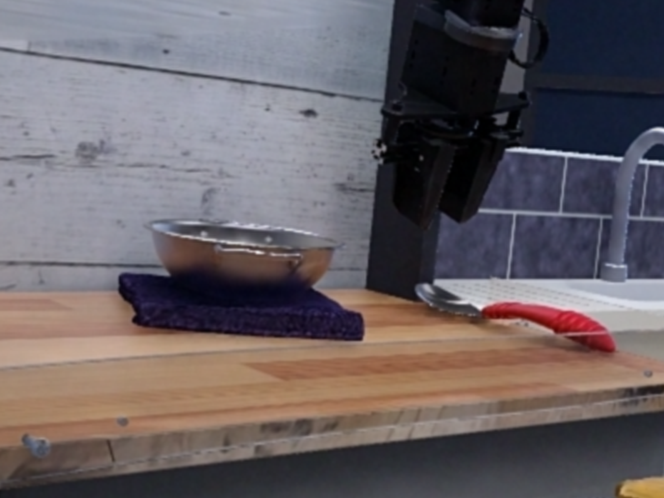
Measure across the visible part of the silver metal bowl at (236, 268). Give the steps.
Actual size ≈ 8.1 cm
Edges: (155, 251), (325, 271)
Apparent size = √((325 − 155)² + (271 − 251)²) = 171 px
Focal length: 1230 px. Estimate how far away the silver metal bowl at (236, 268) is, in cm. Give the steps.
Distance from the camera = focal length × actual size ÷ apparent size = 1230 × 8.1 ÷ 171 = 58.3 cm
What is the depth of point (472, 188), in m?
0.645
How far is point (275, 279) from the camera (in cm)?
56.7
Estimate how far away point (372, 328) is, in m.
0.614
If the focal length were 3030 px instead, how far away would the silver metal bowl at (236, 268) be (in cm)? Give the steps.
Distance from the camera = focal length × actual size ÷ apparent size = 3030 × 8.1 ÷ 171 = 143.5 cm
